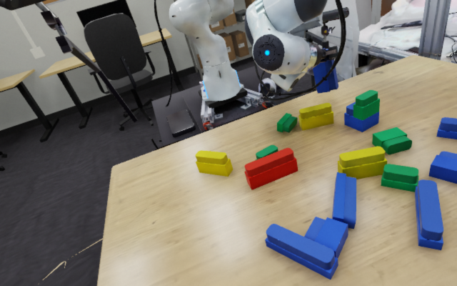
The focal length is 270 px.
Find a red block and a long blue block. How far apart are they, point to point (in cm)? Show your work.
Red block: at (259, 174), depth ≈ 65.6 cm
Long blue block: at (340, 214), depth ≈ 51.4 cm
Difference across the image ≈ 14.7 cm
Depth difference = 65.6 - 51.4 = 14.2 cm
Total distance = √(difference across the image² + depth difference²) = √(14.7² + 14.2²) = 20.4 cm
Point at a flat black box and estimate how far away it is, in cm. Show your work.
Location: (181, 125)
Edge pixels: (170, 127), (191, 119)
Span in pixels = √((191 - 170)² + (127 - 119)²) = 22 px
Physical span ≈ 9.4 cm
Distance = focal length × physical span / span in pixels = 270 × 9.4 / 22 = 115.4 cm
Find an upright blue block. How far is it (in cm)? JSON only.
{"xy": [428, 232], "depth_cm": 44.0}
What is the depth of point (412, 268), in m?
0.435
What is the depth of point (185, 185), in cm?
75.1
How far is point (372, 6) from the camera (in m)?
1.648
